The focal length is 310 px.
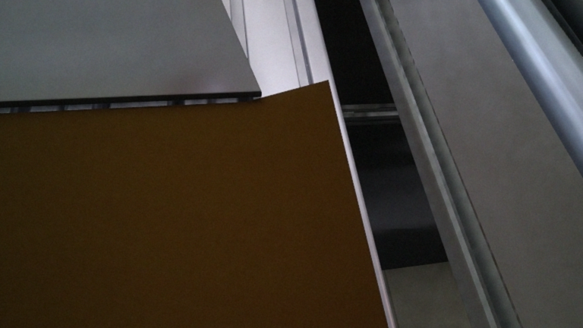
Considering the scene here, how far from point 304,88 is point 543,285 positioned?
5.92 inches

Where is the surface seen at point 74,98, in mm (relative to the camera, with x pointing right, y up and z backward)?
(-116, 35, -163)

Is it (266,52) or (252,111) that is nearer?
(252,111)

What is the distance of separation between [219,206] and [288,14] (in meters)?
0.17

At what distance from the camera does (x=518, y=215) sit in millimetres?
86

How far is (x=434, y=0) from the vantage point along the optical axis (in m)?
0.11

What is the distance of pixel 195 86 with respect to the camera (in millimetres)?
176

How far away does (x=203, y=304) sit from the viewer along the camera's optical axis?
0.13 meters

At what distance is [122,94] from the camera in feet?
0.55

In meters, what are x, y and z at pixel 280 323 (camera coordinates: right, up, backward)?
(-0.005, -0.069, -0.133)

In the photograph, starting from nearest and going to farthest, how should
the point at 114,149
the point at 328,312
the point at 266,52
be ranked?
1. the point at 328,312
2. the point at 114,149
3. the point at 266,52

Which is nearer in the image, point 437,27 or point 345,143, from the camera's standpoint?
point 437,27

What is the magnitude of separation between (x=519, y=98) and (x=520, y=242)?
0.131ft

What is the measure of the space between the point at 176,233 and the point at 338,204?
0.08m

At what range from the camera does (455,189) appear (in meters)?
0.14

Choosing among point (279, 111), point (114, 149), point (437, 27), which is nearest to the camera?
point (437, 27)

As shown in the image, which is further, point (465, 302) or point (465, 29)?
point (465, 302)

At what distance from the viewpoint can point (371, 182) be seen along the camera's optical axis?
899 mm

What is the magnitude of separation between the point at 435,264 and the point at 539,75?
2.812ft

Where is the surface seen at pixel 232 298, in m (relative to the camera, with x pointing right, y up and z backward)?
(-0.026, -0.060, -0.135)

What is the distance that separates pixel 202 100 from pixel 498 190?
152 mm

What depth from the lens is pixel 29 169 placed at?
0.492 feet

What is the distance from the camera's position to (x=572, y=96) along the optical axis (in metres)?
0.07
